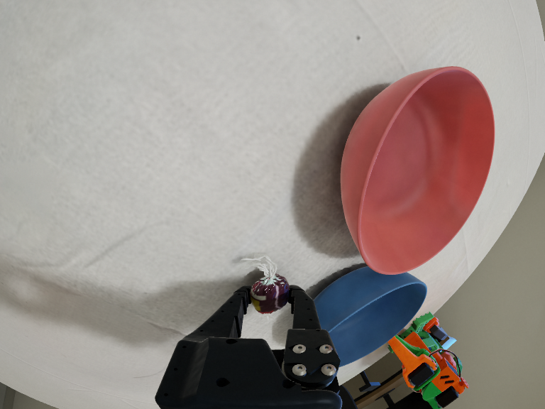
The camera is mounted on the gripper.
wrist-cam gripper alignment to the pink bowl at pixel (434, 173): Right: 12.7 cm, then up: 7.9 cm
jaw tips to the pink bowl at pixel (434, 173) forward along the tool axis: 2.0 cm
